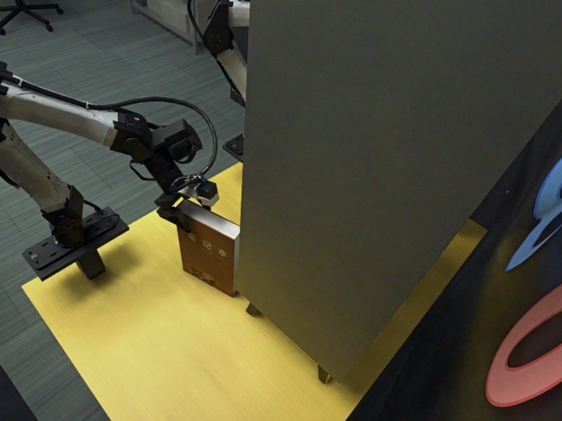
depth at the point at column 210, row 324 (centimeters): 96
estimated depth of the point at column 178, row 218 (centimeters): 80
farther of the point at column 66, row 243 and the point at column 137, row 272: point at column 137, row 272
